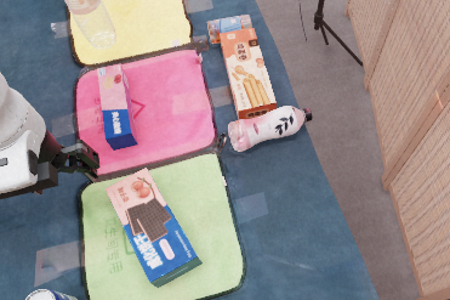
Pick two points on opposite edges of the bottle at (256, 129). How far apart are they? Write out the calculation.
True size ≈ 16.8 cm
Edges: (230, 138), (305, 115)
Size in the image = √((305 - 230)² + (138 - 115)²) = 78 px
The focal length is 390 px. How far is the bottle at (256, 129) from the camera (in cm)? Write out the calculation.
Depth = focal length × true size / size in the image = 390 × 16.8 / 78 = 84.0 cm
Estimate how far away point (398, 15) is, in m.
1.370
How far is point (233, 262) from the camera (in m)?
0.747
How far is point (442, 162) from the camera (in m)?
1.118
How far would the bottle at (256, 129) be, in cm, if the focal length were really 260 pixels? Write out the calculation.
Depth = focal length × true size / size in the image = 260 × 16.8 / 78 = 56.0 cm
